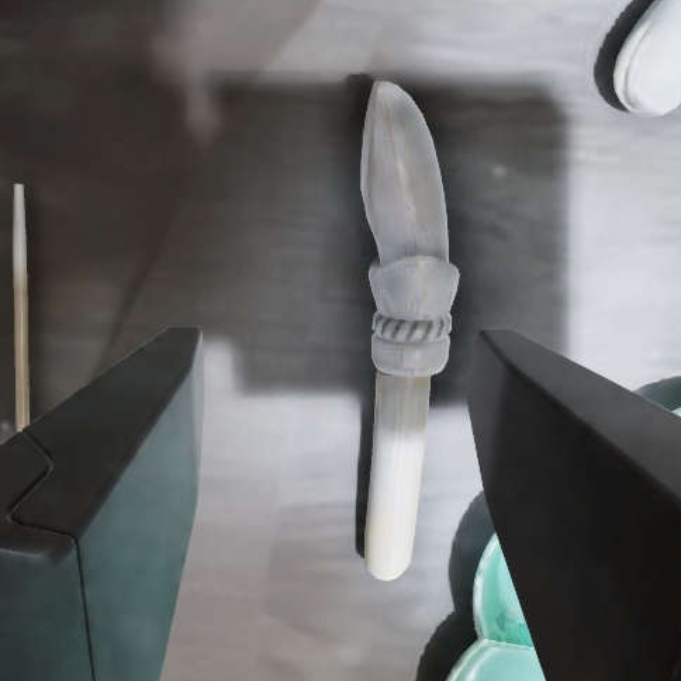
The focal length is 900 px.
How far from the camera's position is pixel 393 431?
0.593 ft

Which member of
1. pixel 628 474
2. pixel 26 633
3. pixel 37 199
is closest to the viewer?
pixel 26 633

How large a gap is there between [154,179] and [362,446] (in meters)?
0.071

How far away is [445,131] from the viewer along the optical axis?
0.604 ft

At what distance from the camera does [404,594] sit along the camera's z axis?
0.661 ft

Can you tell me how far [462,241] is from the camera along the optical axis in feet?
0.619

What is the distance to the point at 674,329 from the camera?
197 millimetres

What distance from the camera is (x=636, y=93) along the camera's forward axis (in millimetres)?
177

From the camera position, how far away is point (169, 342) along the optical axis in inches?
3.87

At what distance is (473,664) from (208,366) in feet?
0.297

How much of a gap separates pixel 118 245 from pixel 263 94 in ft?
0.138

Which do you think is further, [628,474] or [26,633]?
[628,474]

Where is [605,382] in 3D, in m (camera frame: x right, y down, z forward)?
(0.026, 0.004, 0.090)

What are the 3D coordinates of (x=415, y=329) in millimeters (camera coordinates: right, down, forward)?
(14, -2, 173)

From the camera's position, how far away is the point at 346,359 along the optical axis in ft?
0.624

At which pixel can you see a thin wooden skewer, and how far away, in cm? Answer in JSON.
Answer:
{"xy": [20, 211], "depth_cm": 17.5}

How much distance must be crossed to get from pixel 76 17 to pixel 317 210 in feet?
0.197

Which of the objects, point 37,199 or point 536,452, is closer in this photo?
point 536,452
